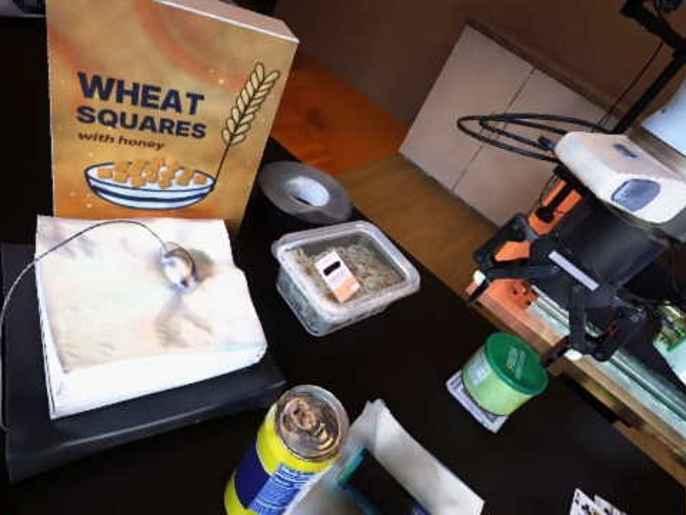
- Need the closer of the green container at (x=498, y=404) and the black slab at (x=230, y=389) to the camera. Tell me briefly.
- That's the black slab.
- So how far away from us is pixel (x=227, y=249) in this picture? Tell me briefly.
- It's 46.5 cm away.
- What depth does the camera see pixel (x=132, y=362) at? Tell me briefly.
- It's roughly 32.5 cm from the lens.
